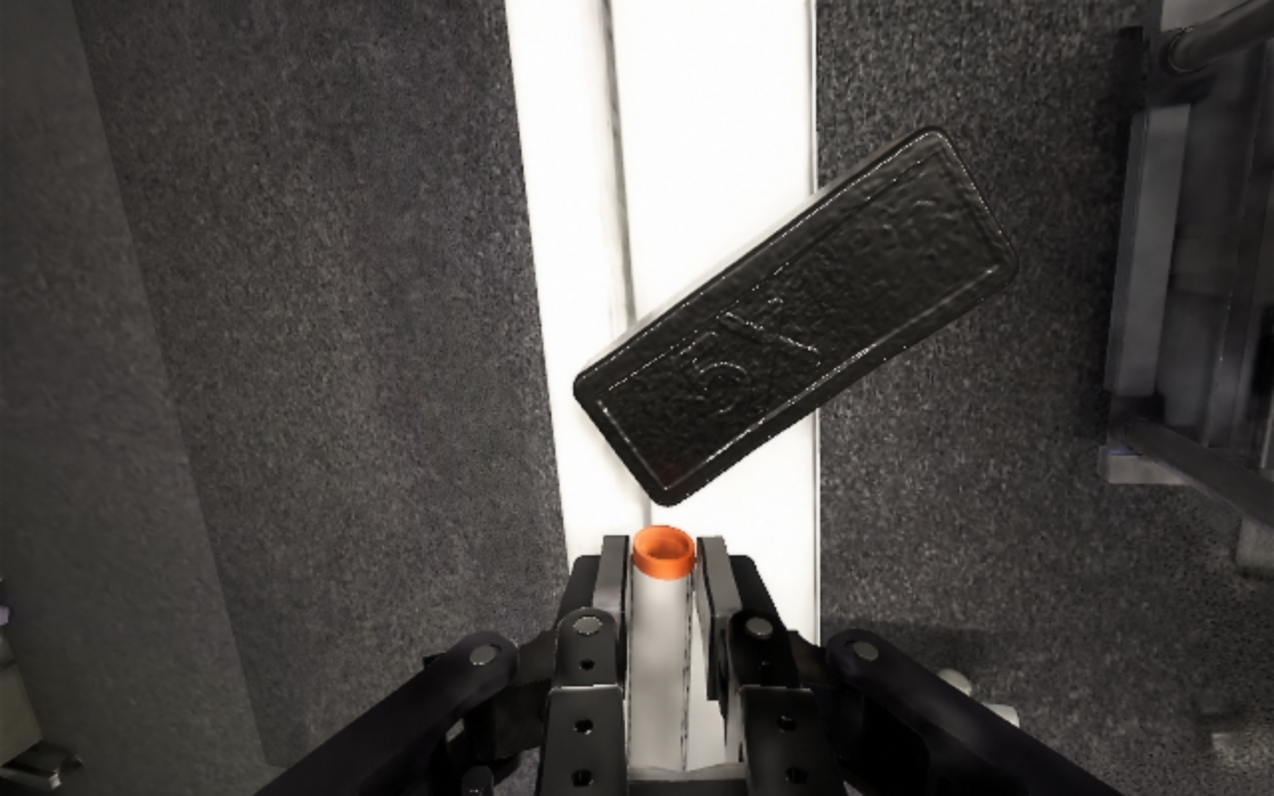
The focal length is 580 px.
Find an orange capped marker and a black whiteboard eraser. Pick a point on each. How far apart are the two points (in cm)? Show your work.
Orange capped marker: pixel (657, 615), depth ≈ 15.0 cm
Black whiteboard eraser: pixel (743, 369), depth ≈ 16.9 cm
Gap across the image ≈ 6.9 cm
Depth gap = 16.9 - 15.0 = 1.9 cm
Distance = √(gap across the image² + depth gap²) = √(6.9² + 1.9²) = 7.2 cm
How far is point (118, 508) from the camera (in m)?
1.548
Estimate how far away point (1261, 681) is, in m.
0.887
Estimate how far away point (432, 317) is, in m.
1.141
